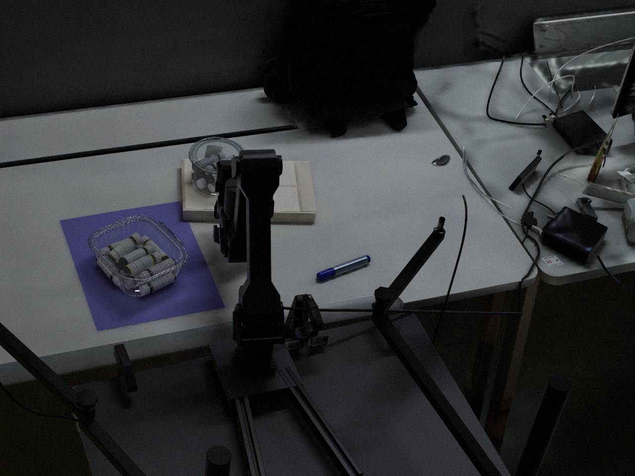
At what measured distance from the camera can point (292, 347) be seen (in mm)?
2364

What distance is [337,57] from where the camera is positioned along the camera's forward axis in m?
2.841

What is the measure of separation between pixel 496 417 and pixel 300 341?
2.795 feet

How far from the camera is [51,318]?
2.404 metres

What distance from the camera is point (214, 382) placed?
230.5cm

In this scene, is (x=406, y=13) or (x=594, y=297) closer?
(x=406, y=13)

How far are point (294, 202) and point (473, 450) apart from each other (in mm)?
866

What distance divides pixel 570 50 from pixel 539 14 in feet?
0.594

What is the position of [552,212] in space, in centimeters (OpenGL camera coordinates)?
(53.3, 5.7, -282.3)

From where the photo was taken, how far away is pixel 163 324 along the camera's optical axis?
2428 mm

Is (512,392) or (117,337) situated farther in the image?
(512,392)

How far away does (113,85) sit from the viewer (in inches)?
113.90

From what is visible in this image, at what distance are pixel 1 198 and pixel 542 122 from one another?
132.0cm

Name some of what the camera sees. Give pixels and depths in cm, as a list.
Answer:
- large power brick [562,237]: 270.7 cm
- blue marker [351,263]: 259.4 cm
- clear plastic box [151,243]: 249.4 cm
- black backpack [354,54]: 285.8 cm
- clear round tub [206,187]: 266.3 cm

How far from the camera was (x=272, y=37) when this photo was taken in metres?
2.963

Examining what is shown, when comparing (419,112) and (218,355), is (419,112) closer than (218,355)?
No

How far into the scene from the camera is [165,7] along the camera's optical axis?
2800 mm

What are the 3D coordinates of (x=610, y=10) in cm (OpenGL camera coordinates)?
(77.7, 60.3, -329.4)
